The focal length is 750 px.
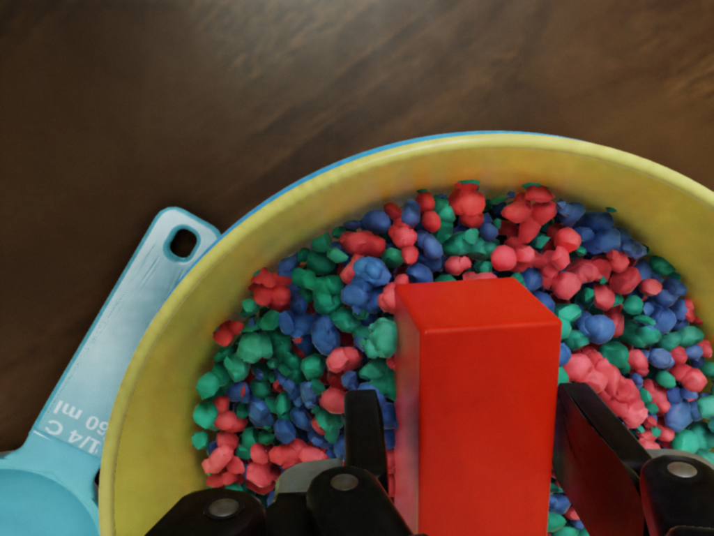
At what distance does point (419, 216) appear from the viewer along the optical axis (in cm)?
17.3

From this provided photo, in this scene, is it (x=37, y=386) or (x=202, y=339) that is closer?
(x=202, y=339)

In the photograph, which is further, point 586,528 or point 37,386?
point 37,386

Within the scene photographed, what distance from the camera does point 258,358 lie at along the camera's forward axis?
0.183 meters

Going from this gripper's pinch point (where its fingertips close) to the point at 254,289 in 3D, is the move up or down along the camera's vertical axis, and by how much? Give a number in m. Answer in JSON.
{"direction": "up", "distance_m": 0.030}

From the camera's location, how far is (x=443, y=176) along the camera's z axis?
0.549ft

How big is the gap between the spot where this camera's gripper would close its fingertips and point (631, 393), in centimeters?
5.4

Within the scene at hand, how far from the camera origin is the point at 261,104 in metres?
0.218

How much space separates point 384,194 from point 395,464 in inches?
2.60

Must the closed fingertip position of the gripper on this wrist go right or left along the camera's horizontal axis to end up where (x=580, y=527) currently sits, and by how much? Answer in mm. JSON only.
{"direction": "right", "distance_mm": 36}

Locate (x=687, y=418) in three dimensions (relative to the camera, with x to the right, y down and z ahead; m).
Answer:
(0.087, 0.039, 0.196)

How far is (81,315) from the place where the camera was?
0.759ft

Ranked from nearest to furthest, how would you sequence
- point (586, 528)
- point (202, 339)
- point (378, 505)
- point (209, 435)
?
point (378, 505), point (586, 528), point (202, 339), point (209, 435)

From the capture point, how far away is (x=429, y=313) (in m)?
0.153

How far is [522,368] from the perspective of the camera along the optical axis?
0.493 feet

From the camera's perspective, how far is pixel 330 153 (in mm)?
223

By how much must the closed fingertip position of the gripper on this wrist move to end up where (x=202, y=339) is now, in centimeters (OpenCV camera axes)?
(-6.0, -1.8, 1.3)

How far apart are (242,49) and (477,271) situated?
0.094m

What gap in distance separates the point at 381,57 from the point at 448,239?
66mm

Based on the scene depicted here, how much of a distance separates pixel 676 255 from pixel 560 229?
2.9cm

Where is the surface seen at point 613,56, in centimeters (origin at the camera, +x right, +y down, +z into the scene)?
(7.5, -6.2, 21.9)

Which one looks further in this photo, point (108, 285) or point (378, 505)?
point (108, 285)

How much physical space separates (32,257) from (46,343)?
0.028m

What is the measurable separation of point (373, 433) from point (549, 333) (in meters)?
0.041

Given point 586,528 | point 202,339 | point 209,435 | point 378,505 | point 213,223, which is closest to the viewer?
point 378,505

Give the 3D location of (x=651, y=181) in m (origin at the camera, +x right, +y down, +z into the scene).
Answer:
(0.061, -0.018, 0.156)

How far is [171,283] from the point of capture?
220 mm
